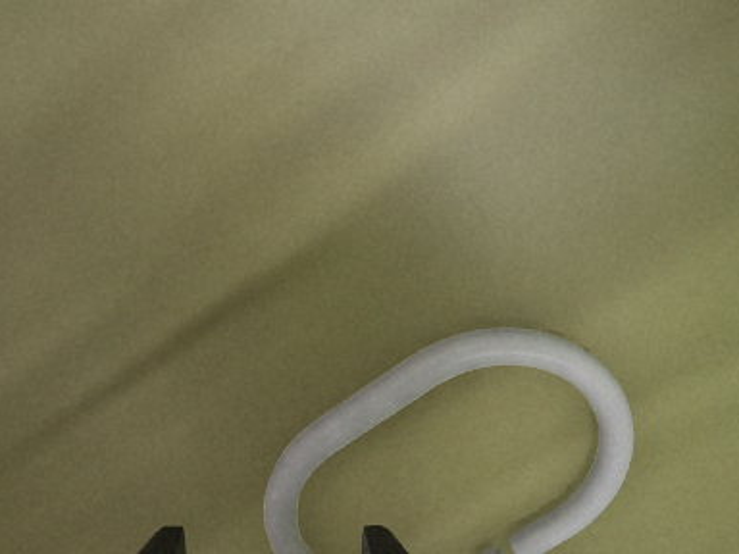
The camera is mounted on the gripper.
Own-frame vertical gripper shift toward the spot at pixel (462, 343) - Up
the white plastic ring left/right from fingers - Right 45 millimeters
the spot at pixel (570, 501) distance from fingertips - 44 millimeters
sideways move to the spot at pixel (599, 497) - Right 46 millimeters
